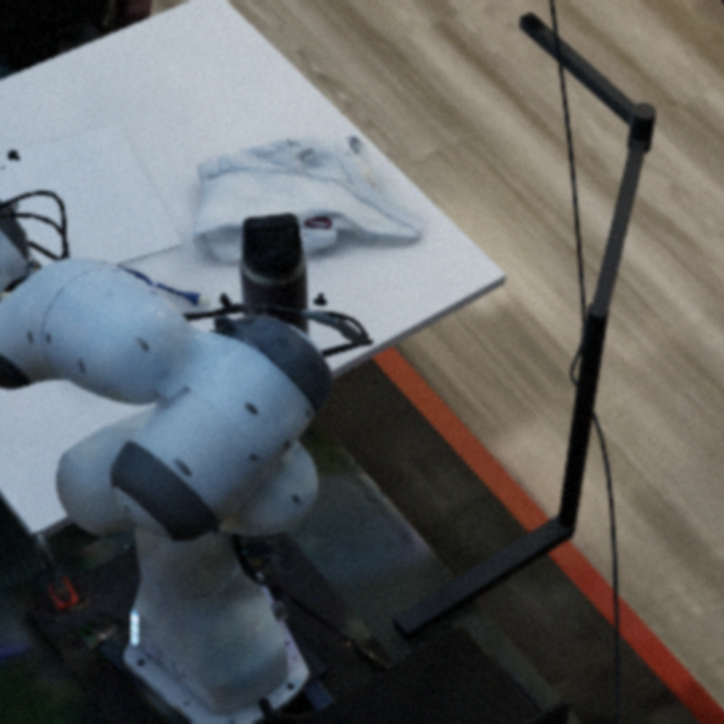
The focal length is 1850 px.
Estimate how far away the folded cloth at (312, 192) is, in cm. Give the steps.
True span ≈ 28.1 cm
Opposite edges: (201, 205), (391, 184)
Span in the image = √((391 − 201)² + (205 − 184)²) = 191 px
Distance from the camera = focal length × true span ÷ span in the image = 1850 × 28.1 ÷ 191 = 272.2 cm
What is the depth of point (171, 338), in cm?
158.5
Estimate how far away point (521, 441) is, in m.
3.397
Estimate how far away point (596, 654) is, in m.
3.129
